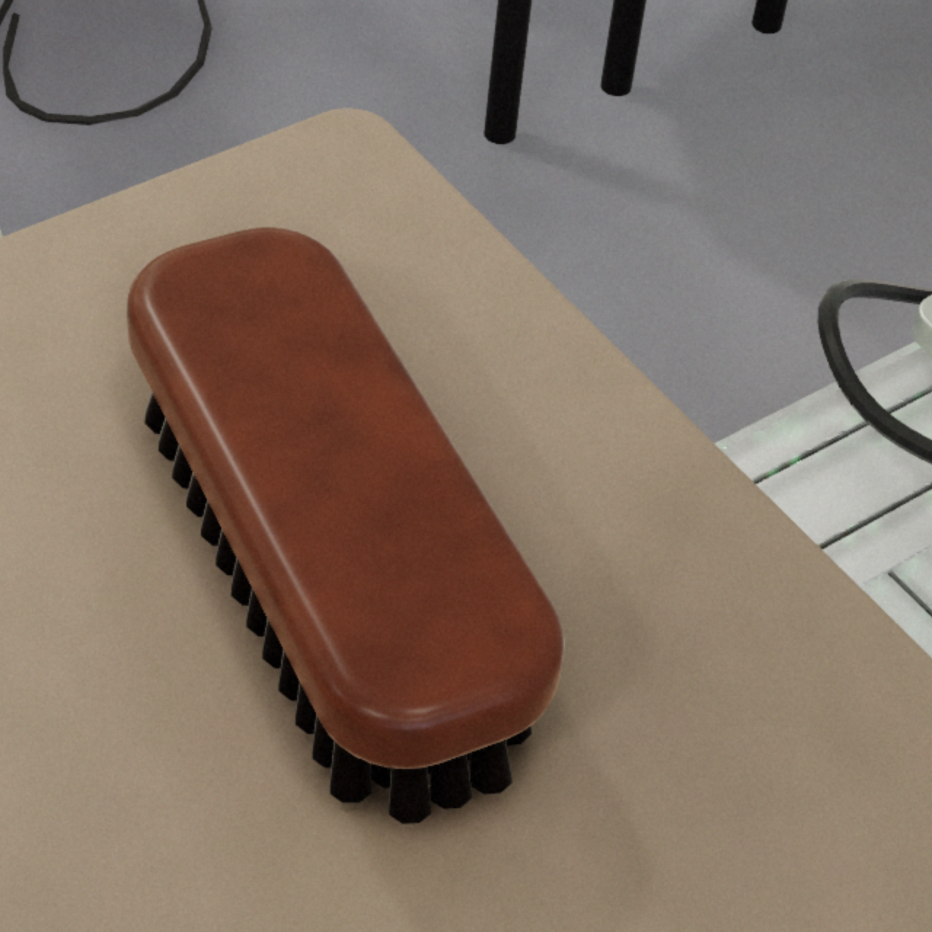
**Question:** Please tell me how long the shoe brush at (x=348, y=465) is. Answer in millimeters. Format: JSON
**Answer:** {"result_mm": 138}

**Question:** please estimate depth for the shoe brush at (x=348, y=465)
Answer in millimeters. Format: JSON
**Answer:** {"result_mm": 423}

